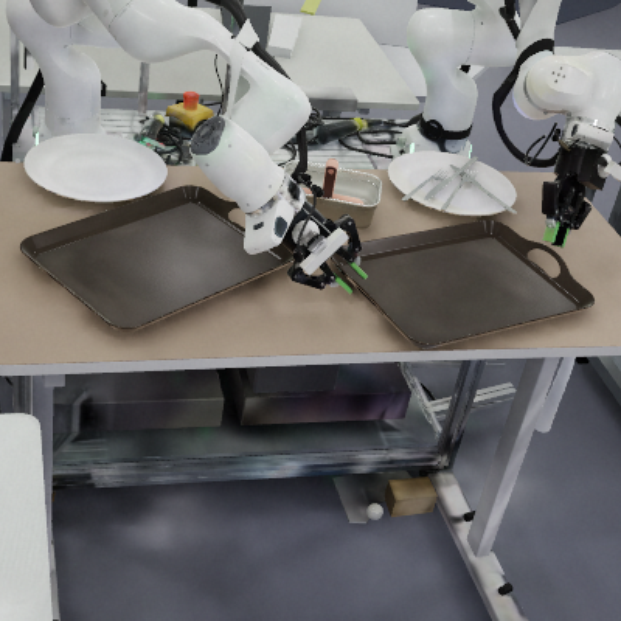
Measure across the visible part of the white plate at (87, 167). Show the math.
Real size ~ 25.6 cm
Edges: (24, 167), (166, 167)
Size in pixels = 166 - 24 = 142 px
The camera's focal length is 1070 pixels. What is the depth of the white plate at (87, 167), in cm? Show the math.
Depth = focal length * real size / size in pixels = 1070 * 25.6 / 142 = 192.9 cm
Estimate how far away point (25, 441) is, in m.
1.381
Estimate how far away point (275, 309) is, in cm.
171.0
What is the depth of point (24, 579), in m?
1.202
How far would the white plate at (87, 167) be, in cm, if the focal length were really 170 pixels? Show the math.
Depth = focal length * real size / size in pixels = 170 * 25.6 / 142 = 30.6 cm
